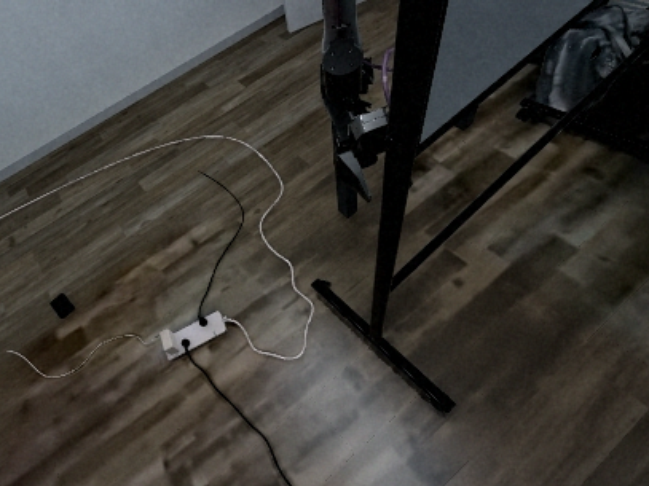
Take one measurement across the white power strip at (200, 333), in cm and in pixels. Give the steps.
Physical size ≈ 22.7 cm
Edges: (162, 348), (224, 324)
Apparent size = √((224 − 162)² + (348 − 324)²) = 66 px
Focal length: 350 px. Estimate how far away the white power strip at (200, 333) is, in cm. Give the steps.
Distance from the camera = focal length × physical size / apparent size = 350 × 22.7 / 66 = 120.4 cm
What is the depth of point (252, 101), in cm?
203.3
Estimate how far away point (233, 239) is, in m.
1.534
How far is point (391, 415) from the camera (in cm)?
107.6
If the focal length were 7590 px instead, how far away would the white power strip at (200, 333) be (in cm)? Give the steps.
Distance from the camera = focal length × physical size / apparent size = 7590 × 22.7 / 66 = 2610.5 cm
